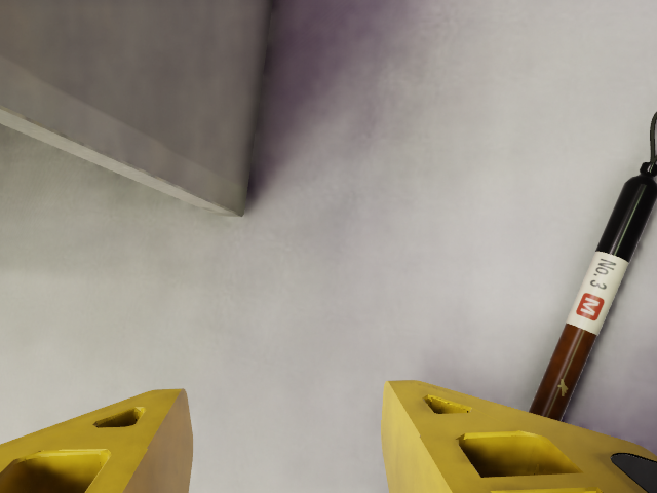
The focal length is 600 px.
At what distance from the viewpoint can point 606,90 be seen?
0.585ft

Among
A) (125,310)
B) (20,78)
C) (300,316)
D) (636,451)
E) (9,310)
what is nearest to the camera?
(636,451)

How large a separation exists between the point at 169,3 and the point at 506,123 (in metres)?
0.108

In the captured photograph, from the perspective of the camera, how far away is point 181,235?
0.749ft

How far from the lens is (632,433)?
161 millimetres

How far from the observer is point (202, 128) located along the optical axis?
19.3cm

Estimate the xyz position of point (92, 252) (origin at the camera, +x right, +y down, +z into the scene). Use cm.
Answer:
(-9.7, 0.2, 24.4)

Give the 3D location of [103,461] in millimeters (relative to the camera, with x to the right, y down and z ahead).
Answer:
(-27, 26, 72)

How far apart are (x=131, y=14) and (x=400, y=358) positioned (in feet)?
0.416

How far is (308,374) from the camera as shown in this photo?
0.652 feet

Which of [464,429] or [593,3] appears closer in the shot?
[464,429]

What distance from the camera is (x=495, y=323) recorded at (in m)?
0.179

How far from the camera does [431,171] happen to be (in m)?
0.194

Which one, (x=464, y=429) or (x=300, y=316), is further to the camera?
(x=300, y=316)

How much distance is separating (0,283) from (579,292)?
0.235 metres

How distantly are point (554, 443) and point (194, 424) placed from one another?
0.164 meters

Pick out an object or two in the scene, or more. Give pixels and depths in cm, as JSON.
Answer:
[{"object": "brown calligraphy brush", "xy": [634, 220], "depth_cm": 16.1}]

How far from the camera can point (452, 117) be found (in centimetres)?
19.5
